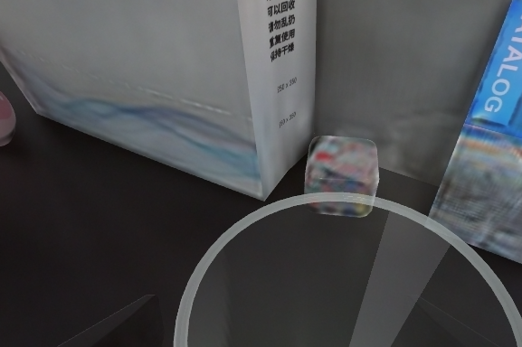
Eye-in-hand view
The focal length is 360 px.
the point at (139, 1) left-right relation to gripper: left
required end effector move to reach the point at (188, 84): left 2 inches / up 2 inches / forward 5 inches
the point at (261, 182) distance along gripper axis: 6 inches
depth to the point at (139, 1): 7 inches
